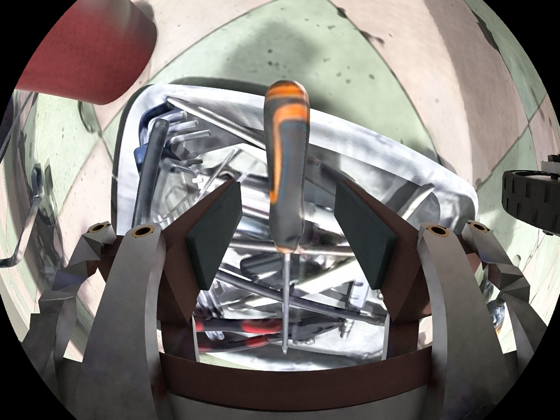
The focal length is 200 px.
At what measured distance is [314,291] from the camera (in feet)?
0.544

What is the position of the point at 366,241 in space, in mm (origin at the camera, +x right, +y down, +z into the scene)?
(29, 10, 62)

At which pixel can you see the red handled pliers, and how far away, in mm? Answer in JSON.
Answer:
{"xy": [210, 324], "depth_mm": 151}

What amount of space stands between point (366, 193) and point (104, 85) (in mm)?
239

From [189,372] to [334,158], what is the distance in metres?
0.166

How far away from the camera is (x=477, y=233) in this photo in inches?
1.32

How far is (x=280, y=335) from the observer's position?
0.588ft

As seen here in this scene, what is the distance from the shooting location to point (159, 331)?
6.74 inches

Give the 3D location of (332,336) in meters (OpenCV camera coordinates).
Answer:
(0.062, 0.150, 0.201)

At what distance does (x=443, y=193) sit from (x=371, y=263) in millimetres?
167

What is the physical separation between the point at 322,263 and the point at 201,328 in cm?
12.2

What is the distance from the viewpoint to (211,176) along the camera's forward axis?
0.124 m

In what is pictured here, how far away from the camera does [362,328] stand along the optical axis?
19.8cm

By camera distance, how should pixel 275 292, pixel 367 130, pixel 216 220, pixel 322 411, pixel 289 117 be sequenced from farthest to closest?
pixel 275 292 → pixel 367 130 → pixel 289 117 → pixel 216 220 → pixel 322 411

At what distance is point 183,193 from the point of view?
0.131 metres

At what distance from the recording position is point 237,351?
183 millimetres

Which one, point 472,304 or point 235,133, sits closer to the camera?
point 472,304

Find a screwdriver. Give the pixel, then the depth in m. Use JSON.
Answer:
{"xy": [287, 208], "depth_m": 0.117}

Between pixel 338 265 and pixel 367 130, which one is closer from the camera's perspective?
pixel 367 130
